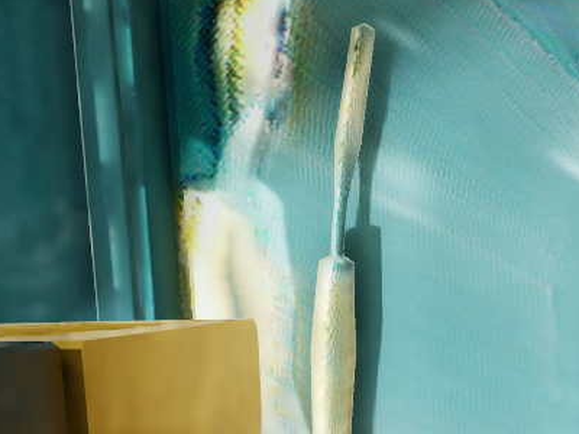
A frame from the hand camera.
Input: Robot, how far are your fingertips from the spot at pixel <52, 271>? In centimetres, please.
Output: 14.2 cm
Input: How far forward along the tool axis does the spot at pixel <306, 290> sit relative to the gripper's fingertips? In centimetres, please.
Output: 10.7 cm
Input: Tell the distance of the fingers tips to the spot at pixel <524, 356>. In centimetres, please.
Output: 10.9 cm
Input: In this wrist-cam shot, is the spot at pixel <306, 290> on the left or the right side of the fingers?
Output: left
